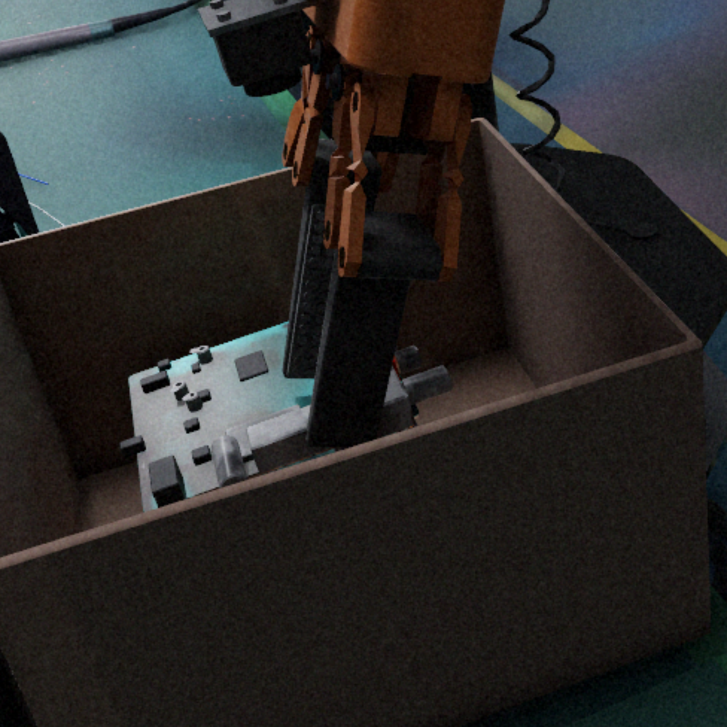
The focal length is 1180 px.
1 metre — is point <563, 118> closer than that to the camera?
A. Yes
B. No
B.
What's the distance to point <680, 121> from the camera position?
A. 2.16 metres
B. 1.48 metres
A.
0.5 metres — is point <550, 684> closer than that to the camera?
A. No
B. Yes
B.
